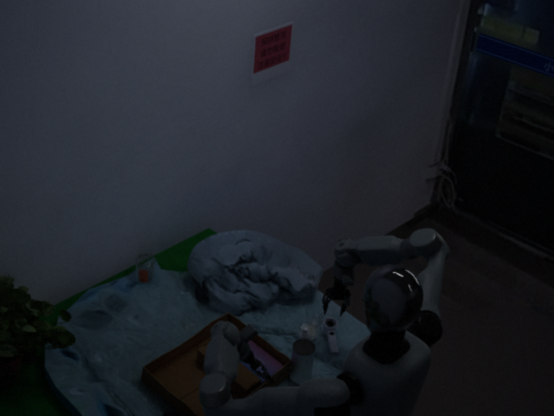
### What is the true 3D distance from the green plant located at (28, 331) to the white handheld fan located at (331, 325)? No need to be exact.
approximately 117 cm

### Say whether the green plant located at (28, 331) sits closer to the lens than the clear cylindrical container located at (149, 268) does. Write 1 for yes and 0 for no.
1

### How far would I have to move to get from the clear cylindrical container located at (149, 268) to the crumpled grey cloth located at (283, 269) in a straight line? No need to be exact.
approximately 55 cm

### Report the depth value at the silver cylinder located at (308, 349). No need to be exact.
approximately 339 cm

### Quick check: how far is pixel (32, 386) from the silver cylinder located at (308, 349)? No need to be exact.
approximately 101 cm

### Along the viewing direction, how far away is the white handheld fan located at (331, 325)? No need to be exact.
approximately 366 cm

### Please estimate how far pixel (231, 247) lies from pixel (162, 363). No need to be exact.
approximately 59 cm

